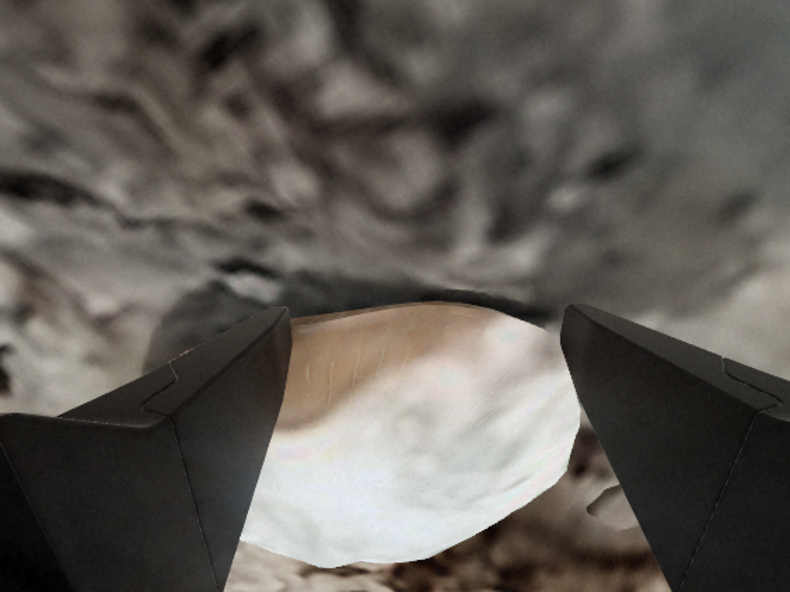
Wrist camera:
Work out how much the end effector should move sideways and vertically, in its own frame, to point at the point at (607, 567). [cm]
right by 7.6 and down by 11.5

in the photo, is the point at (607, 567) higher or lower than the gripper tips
lower

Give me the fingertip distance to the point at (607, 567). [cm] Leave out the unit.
13.9

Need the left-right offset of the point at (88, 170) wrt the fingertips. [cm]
left by 8.2

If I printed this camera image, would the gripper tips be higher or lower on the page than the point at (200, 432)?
higher

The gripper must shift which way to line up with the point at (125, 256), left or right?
left

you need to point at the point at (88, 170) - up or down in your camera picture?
up

